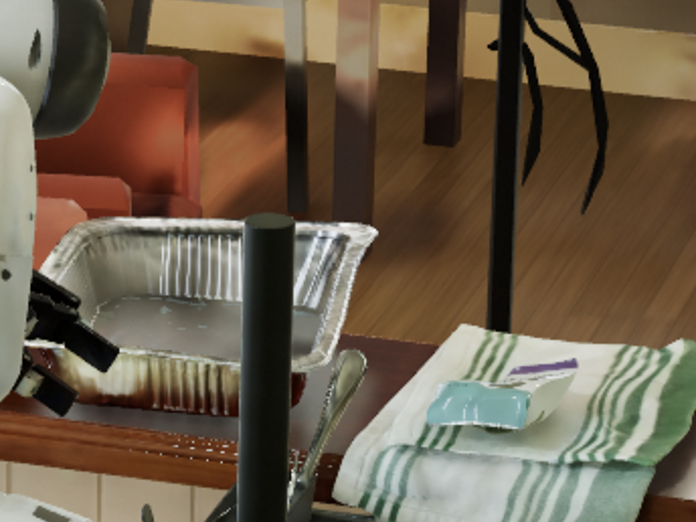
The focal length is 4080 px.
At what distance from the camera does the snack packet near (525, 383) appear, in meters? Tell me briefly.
It's 3.16 meters away.
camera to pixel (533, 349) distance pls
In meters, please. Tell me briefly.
The camera is 3.38 meters from pixel (533, 349).
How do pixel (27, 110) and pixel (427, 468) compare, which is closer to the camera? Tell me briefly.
Pixel (27, 110) is closest.
